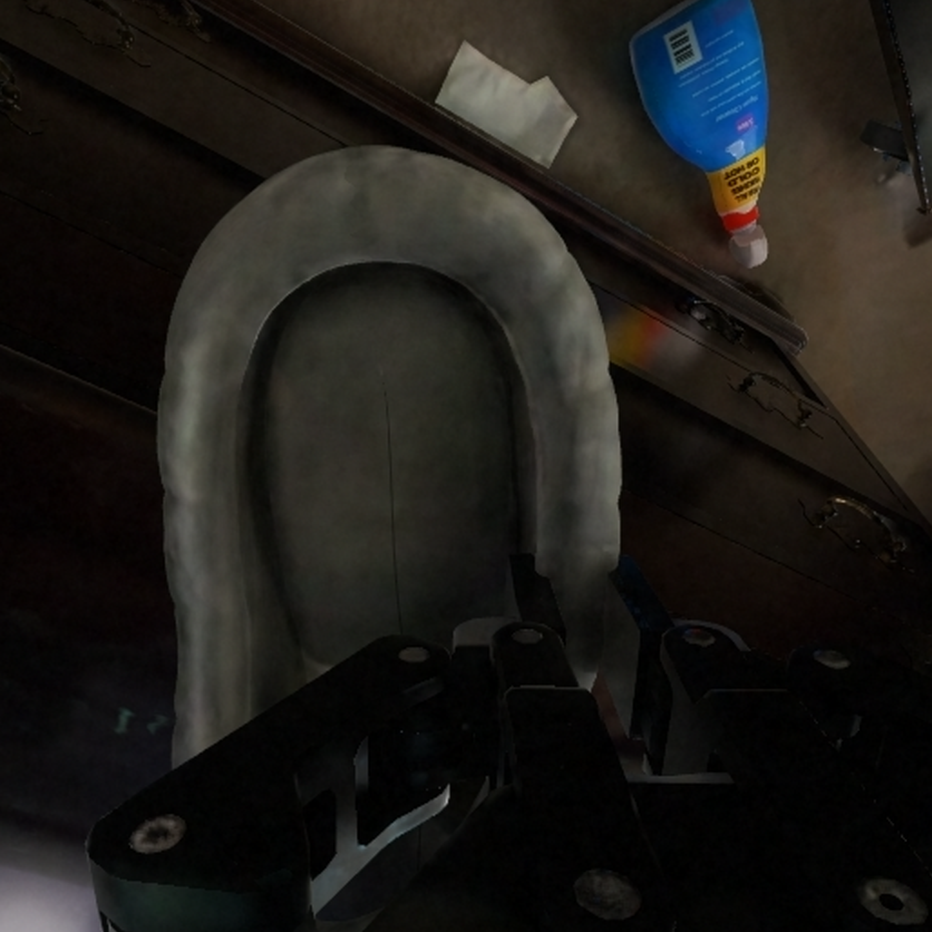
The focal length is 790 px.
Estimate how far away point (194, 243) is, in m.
0.363
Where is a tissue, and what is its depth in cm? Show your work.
Position in the image: (486, 104)
Edges: (449, 68), (567, 133)
Size in pixels = √((567 − 449)² + (133 − 68)²) = 135 px
Actual size ≈ 14.3 cm
Distance from the camera = focal length × actual size ÷ size in pixels = 790 × 14.3 ÷ 135 = 83.7 cm
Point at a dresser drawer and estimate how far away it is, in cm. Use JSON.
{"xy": [29, 283], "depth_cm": 26.6}
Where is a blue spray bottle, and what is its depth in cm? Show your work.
Position in the image: (711, 37)
Edges: (682, 2), (742, 213)
Size in pixels = √((742 − 682)² + (213 − 2)²) = 219 px
Actual size ≈ 20.9 cm
Distance from the camera = focal length × actual size ÷ size in pixels = 790 × 20.9 ÷ 219 = 75.4 cm
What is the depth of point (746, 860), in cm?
8.2
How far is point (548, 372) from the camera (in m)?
0.138
